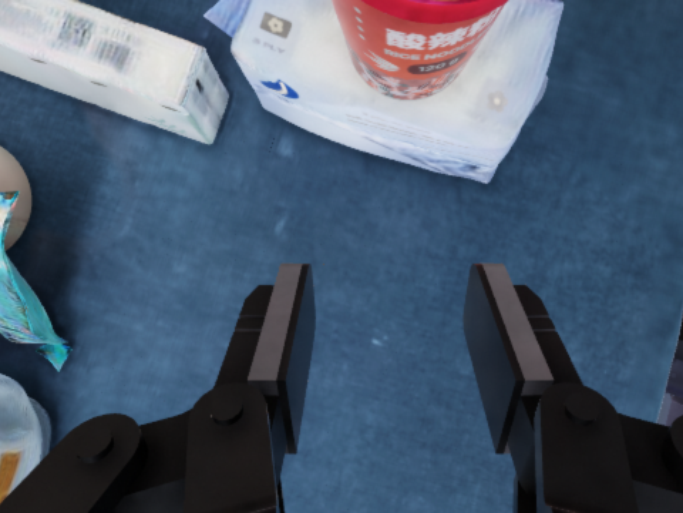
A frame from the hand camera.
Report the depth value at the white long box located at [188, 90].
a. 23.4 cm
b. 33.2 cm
b.
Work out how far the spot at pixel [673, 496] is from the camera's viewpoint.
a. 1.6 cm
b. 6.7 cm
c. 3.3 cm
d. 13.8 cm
b.
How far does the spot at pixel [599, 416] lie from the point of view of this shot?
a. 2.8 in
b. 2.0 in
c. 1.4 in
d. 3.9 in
a.
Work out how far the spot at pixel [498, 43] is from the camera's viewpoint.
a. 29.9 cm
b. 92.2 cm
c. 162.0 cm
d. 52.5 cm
a.
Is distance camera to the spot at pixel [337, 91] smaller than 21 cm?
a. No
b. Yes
a.
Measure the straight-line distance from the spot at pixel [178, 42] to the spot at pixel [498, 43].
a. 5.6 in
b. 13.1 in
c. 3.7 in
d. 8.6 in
d.
